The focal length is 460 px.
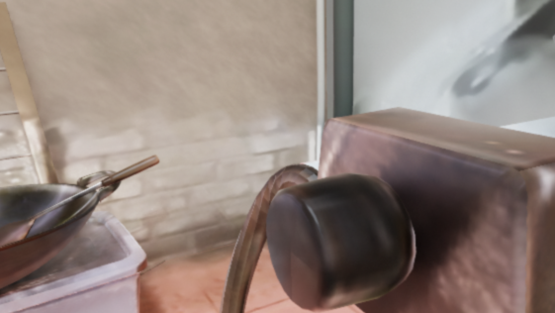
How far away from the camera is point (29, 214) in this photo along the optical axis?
1.021 metres

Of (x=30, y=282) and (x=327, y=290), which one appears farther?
(x=30, y=282)

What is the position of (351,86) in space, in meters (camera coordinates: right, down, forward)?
(0.236, -0.221, 1.440)

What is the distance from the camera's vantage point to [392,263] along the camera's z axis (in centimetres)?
12.2

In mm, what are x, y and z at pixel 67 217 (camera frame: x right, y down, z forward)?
(-444, 129, 979)

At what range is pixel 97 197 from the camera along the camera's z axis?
0.905 meters

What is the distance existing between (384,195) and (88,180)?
0.991 metres

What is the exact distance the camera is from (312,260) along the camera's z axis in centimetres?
11.9

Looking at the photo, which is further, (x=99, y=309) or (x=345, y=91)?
(x=345, y=91)

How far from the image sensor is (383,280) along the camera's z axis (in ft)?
0.403

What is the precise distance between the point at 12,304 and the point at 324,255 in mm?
836

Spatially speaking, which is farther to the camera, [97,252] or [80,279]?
[97,252]

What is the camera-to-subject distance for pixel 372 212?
0.402 feet

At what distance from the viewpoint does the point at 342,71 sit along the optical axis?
141.8 centimetres

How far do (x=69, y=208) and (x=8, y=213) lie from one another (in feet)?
0.499

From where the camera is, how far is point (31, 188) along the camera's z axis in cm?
104.5

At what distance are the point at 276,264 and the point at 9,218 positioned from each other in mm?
1062
